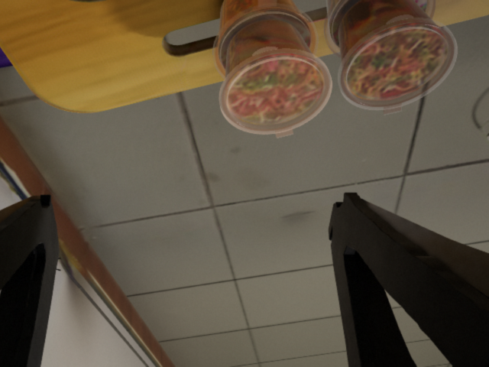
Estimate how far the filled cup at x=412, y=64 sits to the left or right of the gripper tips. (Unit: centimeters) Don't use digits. Ten centimetres right.
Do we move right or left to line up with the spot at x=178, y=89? Left.
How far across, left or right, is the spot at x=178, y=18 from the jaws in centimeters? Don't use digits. One centimetre left.
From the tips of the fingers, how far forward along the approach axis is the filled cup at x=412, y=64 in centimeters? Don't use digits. Fourteen centimetres.
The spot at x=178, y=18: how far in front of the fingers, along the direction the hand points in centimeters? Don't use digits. Twenty centimetres.
